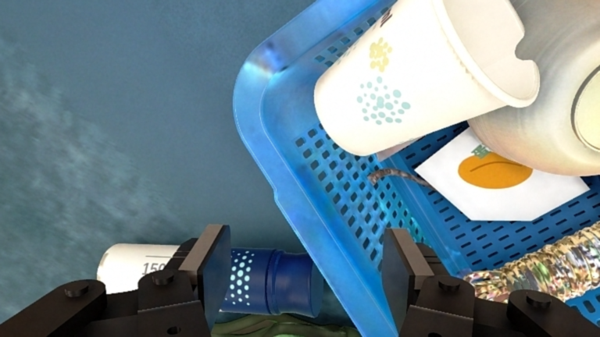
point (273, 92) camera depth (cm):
22.5
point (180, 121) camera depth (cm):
35.1
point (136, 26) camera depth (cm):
34.1
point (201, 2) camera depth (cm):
32.5
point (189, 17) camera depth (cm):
33.0
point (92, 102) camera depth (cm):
36.6
